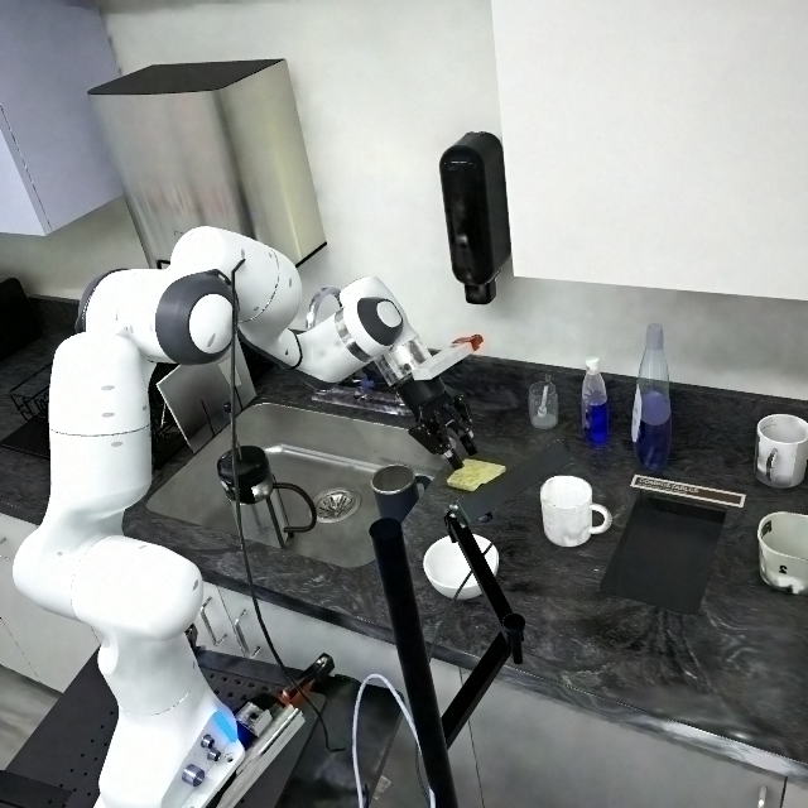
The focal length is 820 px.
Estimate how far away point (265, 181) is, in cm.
148.4
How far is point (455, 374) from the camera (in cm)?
169.8
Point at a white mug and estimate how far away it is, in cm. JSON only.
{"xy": [558, 520], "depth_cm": 129.1}
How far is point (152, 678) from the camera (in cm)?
101.4
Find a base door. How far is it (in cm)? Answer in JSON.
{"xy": [15, 657], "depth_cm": 221.7}
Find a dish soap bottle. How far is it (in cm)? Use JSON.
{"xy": [650, 451], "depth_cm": 140.6}
